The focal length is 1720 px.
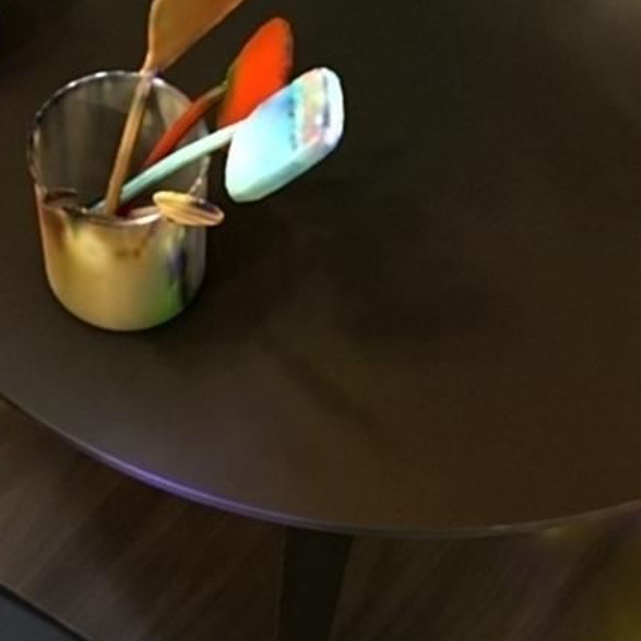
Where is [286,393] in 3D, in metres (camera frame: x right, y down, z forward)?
(-0.026, 0.056, 1.324)

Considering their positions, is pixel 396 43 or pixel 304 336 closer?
pixel 304 336

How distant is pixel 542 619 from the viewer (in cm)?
203.2

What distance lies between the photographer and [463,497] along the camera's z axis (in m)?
1.291

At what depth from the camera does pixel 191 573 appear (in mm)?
2032

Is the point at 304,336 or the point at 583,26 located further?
the point at 583,26

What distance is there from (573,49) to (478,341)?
1.002 ft

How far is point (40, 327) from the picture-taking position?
1338 mm

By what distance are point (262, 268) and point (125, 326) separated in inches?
4.83

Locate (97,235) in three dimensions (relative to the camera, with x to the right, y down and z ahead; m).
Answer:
(-0.159, -0.060, 1.223)

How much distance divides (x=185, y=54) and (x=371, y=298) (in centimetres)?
28.2

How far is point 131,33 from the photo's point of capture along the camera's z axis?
148.0 centimetres

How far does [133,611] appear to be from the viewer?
2005 millimetres

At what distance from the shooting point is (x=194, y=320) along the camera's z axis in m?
1.349

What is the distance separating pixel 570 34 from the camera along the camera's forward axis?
1.508m

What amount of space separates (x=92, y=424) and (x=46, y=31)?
1.231 ft
